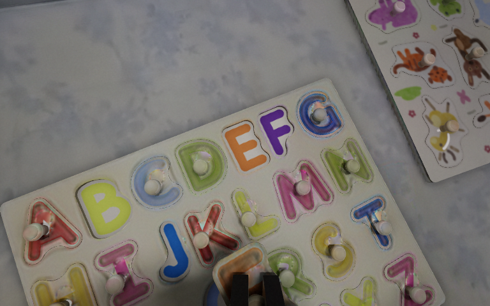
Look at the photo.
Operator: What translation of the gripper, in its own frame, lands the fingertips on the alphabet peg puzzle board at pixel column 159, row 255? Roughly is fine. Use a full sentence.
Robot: The gripper should go 7 cm left, 3 cm down and 6 cm forward.
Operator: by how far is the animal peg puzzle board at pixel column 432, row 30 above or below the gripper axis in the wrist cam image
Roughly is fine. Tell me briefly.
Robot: 17 cm up relative to the gripper axis.
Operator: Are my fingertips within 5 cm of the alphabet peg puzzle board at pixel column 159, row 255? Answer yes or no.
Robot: No.
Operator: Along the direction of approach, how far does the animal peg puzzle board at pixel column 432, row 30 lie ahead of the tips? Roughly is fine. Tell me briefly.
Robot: 18 cm from the fingertips.
